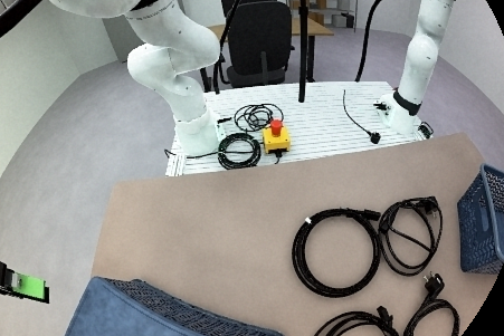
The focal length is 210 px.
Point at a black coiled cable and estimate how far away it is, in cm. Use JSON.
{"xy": [383, 317], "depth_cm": 17.3}
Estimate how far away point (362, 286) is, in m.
0.243
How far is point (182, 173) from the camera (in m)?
0.644
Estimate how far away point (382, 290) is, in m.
0.229
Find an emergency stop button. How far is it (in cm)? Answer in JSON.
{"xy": [279, 135], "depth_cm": 63.0}
